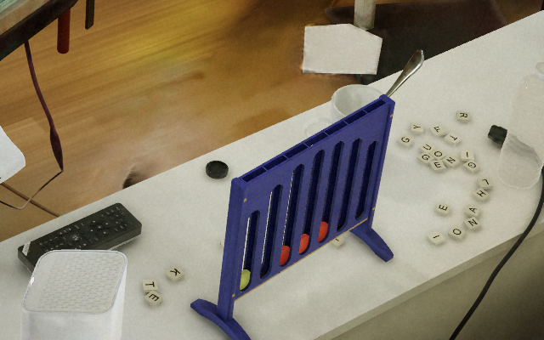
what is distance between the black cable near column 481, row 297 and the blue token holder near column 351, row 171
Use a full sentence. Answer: The segment joining the black cable near column 481, row 297 and the blue token holder near column 351, row 171 has a length of 0.27m.
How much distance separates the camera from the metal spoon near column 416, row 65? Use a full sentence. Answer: From the viewpoint of this photo, the metal spoon near column 416, row 65 is 2.34m away.
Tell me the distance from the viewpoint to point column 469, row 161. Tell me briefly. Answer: From the lens, point column 469, row 161 is about 2.43m away.
